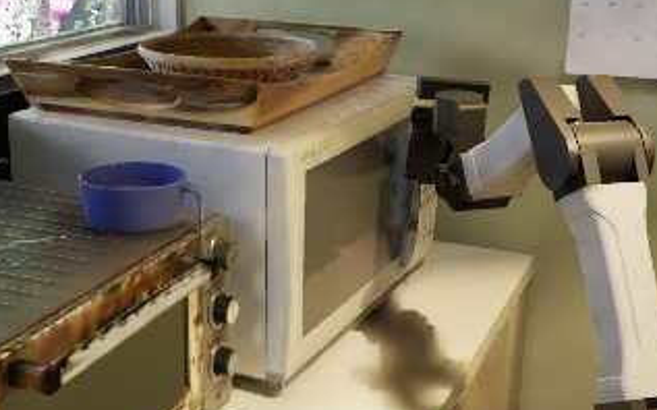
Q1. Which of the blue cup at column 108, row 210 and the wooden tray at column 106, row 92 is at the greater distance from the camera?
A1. The wooden tray lies farther out.

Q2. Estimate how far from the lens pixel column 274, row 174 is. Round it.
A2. Approximately 1.2 m.

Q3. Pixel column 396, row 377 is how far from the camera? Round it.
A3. 1.3 m.

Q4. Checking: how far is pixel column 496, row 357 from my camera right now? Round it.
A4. 1.5 m or so.

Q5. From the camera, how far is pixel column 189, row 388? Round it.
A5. It's roughly 1.1 m from the lens.

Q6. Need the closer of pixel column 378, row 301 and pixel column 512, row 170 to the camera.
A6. Pixel column 512, row 170 is closer.

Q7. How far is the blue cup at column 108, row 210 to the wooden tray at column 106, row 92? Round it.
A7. I get 0.4 m.

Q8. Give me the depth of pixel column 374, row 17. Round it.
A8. Its depth is about 1.7 m.

